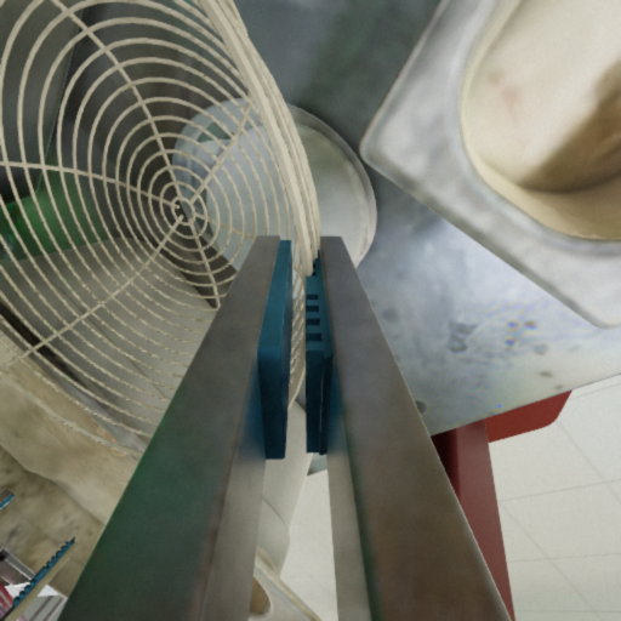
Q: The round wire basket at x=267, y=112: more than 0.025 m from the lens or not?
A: yes
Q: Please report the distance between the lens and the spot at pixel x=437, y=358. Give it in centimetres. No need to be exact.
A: 25 cm
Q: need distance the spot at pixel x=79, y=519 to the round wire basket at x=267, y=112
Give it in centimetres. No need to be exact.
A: 70 cm
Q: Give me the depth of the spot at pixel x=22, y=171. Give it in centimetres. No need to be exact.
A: 27 cm
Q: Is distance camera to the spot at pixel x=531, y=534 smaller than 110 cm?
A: no
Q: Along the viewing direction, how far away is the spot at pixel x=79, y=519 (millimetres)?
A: 520 mm
